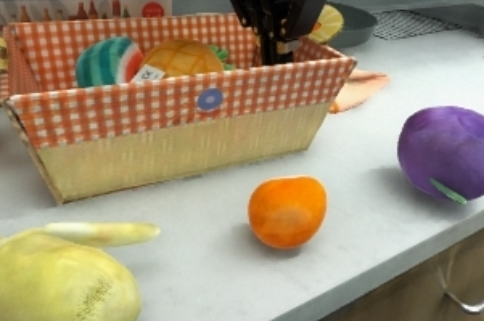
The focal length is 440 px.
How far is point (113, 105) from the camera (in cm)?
30.2
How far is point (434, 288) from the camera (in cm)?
41.1
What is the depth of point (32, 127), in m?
0.285
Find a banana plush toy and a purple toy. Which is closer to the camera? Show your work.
Banana plush toy: pixel (36, 270), depth ≈ 21.3 cm
Purple toy: pixel (459, 146), depth ≈ 33.4 cm
Depths: 21.3 < 33.4
Closer to the camera: banana plush toy
